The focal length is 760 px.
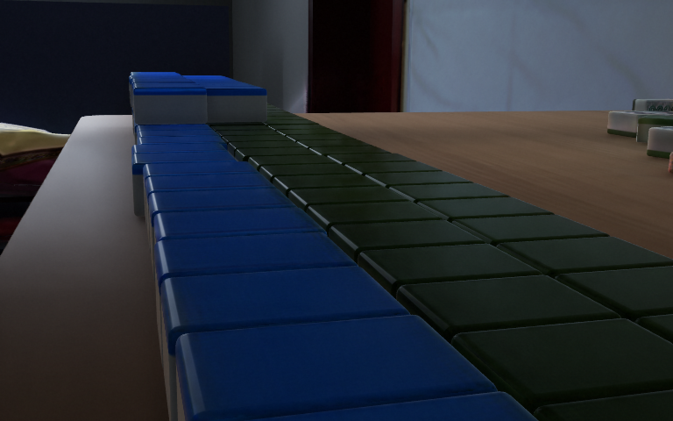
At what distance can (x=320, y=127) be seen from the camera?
48.2cm

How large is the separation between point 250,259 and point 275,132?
29.2cm

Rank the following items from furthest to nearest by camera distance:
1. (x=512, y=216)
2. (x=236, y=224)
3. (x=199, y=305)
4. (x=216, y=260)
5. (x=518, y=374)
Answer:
(x=512, y=216), (x=236, y=224), (x=216, y=260), (x=199, y=305), (x=518, y=374)

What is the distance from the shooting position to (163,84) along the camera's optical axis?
1.595 ft

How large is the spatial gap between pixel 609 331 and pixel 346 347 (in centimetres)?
5.0

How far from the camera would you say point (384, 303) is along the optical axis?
0.139m

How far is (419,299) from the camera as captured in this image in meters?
0.151

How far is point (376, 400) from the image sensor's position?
0.332ft

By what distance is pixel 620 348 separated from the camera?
0.127 m

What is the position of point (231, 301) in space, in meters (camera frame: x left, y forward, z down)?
(0.019, 0.139, 0.017)

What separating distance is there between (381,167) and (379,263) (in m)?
0.149

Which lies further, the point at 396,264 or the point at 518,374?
the point at 396,264

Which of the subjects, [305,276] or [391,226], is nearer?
[305,276]

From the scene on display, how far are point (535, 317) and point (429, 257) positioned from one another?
0.044 m

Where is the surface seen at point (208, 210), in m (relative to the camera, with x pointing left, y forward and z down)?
(0.037, 0.219, 0.000)

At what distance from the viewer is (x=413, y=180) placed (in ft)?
0.951

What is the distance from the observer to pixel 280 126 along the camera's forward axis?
0.484 metres

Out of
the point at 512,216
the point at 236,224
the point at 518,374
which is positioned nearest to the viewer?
the point at 518,374

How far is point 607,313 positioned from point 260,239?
81mm

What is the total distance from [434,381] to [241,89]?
41.2 cm

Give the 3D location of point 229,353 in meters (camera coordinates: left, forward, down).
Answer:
(0.016, 0.115, 0.022)

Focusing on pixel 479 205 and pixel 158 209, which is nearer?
pixel 158 209

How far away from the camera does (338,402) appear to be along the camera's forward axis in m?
0.100
